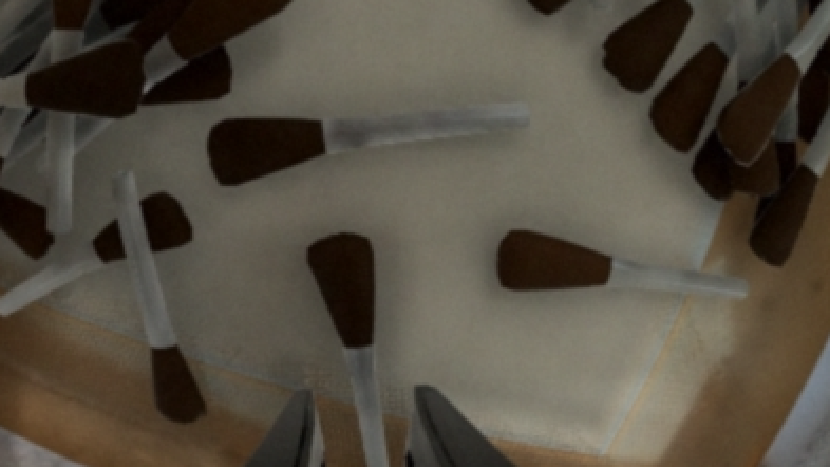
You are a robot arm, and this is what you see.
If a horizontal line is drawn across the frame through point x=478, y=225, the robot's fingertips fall below it.
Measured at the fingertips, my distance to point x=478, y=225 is 4.2 centimetres.
